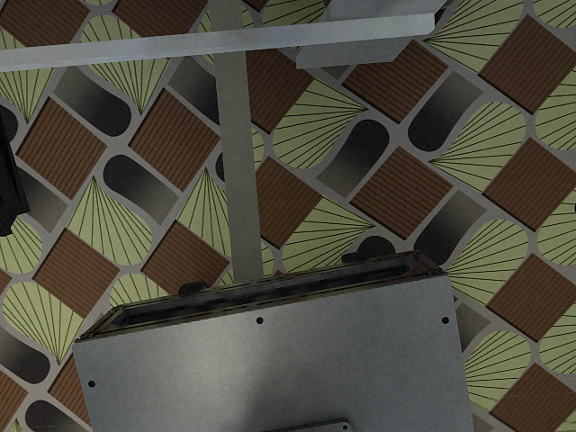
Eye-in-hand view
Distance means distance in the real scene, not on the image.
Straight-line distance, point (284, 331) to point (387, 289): 14.7 cm.
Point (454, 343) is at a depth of 68.5 cm.
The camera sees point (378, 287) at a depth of 67.7 cm.
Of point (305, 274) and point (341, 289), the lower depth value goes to point (341, 289).
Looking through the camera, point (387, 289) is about 67.7 cm away.
